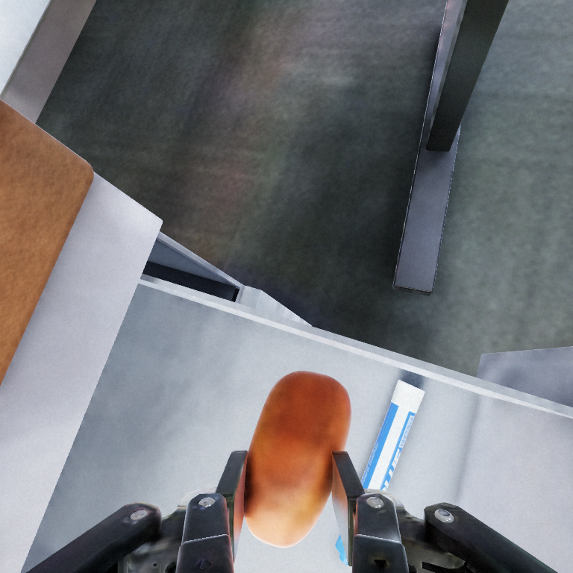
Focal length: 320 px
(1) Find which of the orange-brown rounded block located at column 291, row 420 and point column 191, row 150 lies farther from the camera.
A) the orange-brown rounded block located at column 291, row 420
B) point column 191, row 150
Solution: B) point column 191, row 150
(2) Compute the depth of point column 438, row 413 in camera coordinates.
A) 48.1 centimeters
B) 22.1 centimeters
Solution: B) 22.1 centimeters
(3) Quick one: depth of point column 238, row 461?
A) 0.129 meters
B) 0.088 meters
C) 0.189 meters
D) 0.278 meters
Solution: A) 0.129 meters
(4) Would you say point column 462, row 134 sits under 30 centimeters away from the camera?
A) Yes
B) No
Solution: B) No
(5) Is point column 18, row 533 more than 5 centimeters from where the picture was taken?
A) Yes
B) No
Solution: A) Yes
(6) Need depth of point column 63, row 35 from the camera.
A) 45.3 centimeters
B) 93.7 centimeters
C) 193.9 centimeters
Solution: B) 93.7 centimeters
